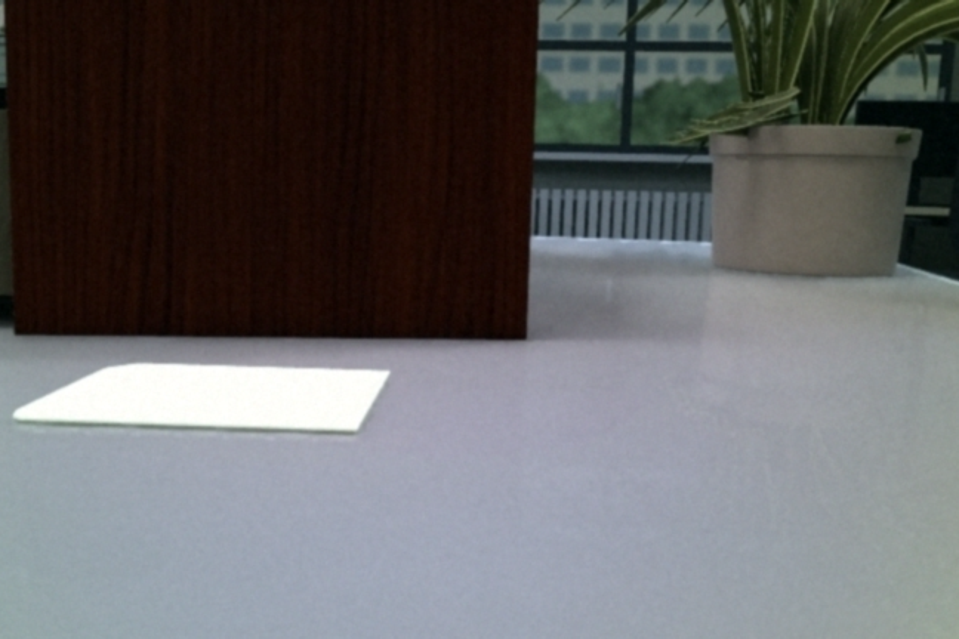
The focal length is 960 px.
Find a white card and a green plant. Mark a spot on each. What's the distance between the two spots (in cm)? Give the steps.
White card: at (207, 401), depth ≈ 33.2 cm
Green plant: at (789, 197), depth ≈ 83.9 cm
Offset in the image plane ≈ 41.9 cm
Depth offset = 83.9 − 33.2 = 50.7 cm
Straight-line distance = √(offset in the image plane² + depth offset²) = √(41.9² + 50.7²) = 65.8 cm
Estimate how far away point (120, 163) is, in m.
0.455
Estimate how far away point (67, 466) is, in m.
0.264
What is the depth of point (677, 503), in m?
0.246
